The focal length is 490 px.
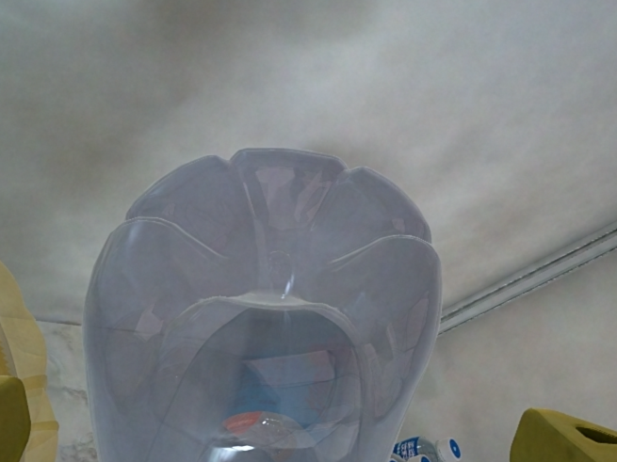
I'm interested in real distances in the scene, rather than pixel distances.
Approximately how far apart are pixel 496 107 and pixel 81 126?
32.8cm

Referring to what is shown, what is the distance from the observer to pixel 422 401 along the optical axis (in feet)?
2.792

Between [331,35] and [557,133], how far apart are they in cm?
28.0

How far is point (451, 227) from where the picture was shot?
1.932 ft

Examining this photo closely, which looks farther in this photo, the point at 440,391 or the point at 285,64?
the point at 440,391

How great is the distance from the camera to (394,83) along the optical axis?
0.367m

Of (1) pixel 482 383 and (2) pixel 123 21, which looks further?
(1) pixel 482 383

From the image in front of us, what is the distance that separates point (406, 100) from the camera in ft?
1.266

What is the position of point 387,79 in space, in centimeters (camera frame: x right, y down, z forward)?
(5.8, -11.1, 36.2)

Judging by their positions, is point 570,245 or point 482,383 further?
point 482,383

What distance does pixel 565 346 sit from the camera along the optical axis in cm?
73.3

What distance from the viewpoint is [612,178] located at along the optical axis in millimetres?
592

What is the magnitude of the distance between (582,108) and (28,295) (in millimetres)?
552

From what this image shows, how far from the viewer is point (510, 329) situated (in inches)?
31.07

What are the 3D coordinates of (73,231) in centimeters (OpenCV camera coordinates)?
(-19.7, 0.0, 41.2)

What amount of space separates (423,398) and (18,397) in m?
0.846

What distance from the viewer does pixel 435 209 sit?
21.36 inches
